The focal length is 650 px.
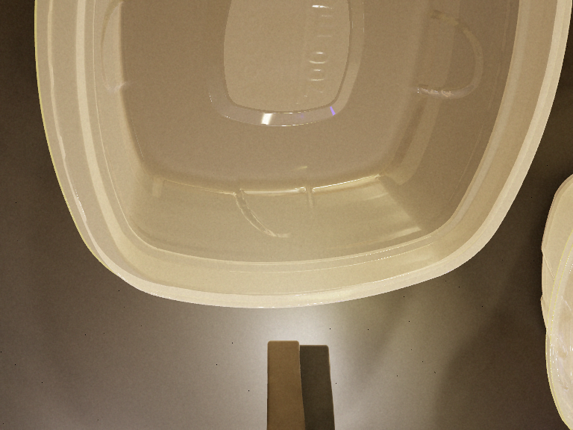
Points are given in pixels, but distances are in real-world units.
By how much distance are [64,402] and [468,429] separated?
240 mm

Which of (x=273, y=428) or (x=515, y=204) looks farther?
(x=515, y=204)

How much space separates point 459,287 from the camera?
0.34 metres

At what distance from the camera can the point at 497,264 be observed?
13.50 inches

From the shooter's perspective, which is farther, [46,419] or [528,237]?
[528,237]

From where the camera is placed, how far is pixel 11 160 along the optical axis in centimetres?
25.3

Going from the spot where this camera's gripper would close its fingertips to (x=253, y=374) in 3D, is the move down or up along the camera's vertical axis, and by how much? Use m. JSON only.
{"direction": "down", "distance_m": 0.046}

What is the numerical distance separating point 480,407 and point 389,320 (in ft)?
0.33

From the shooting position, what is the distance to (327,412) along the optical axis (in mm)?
127

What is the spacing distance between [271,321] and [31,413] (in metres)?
0.12

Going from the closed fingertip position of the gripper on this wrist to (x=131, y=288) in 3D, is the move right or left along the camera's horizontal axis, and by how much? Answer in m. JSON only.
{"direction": "left", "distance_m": 0.073}

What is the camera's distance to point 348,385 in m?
0.36

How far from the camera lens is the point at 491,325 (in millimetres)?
363

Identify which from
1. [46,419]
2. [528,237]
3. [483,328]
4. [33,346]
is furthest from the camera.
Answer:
[483,328]

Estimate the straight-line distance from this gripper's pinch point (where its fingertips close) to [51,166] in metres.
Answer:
0.15

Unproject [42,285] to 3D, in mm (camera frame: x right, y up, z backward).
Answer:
(-106, -31, -282)

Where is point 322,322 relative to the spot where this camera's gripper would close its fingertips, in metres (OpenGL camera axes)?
(0.015, -0.019, -0.181)

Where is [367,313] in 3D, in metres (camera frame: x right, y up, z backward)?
(0.042, -0.051, -0.336)

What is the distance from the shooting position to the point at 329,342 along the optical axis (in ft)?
1.11

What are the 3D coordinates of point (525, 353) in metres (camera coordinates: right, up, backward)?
(0.140, -0.081, -0.382)

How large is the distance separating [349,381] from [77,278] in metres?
0.16

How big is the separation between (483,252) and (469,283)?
1.9 cm

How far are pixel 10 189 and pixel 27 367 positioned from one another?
9.1 cm

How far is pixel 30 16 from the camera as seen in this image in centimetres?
23.1

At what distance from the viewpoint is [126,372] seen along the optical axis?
1.035ft

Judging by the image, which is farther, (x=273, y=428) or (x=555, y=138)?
(x=555, y=138)

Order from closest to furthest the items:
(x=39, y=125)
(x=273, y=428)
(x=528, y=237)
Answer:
(x=273, y=428), (x=39, y=125), (x=528, y=237)
